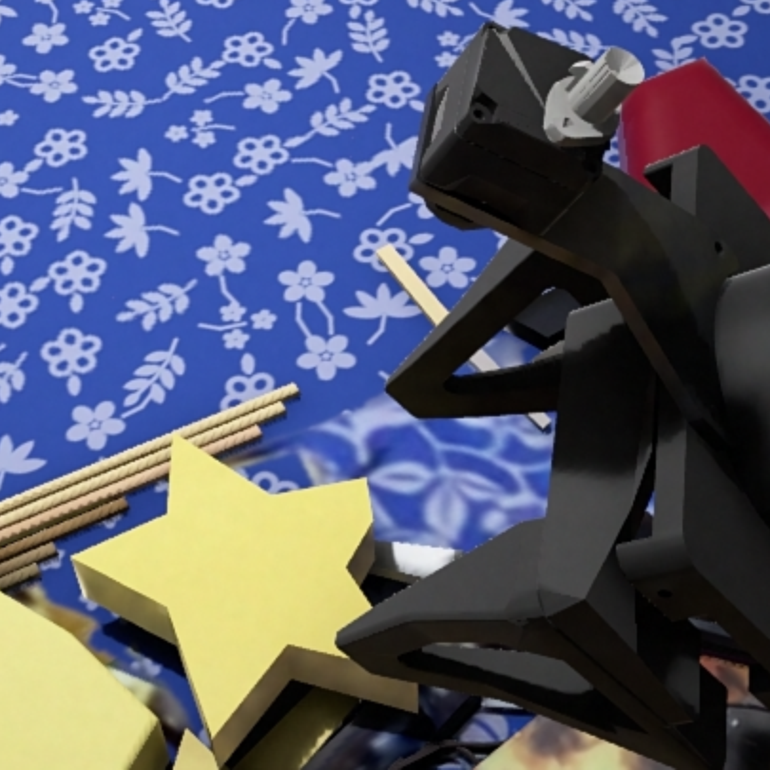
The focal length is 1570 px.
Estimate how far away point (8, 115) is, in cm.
57.5
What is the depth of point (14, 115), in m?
0.57
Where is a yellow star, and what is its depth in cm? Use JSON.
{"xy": [240, 582], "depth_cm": 39.9}
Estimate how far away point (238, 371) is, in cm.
48.4
